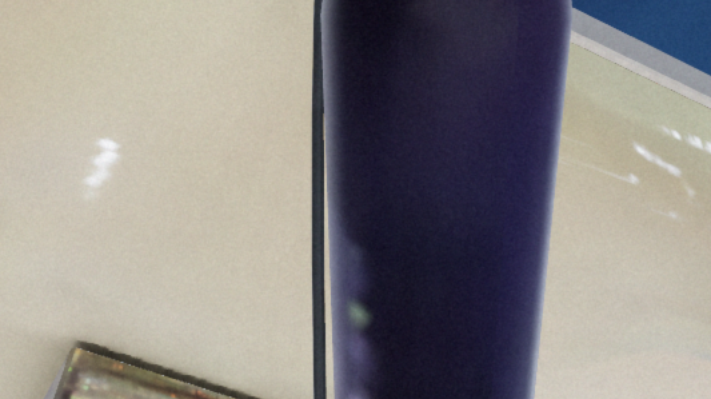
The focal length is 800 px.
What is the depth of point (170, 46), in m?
0.24
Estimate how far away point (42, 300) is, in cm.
29.4
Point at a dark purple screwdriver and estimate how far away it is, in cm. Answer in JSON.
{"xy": [419, 11], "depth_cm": 6.1}
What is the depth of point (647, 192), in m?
0.29
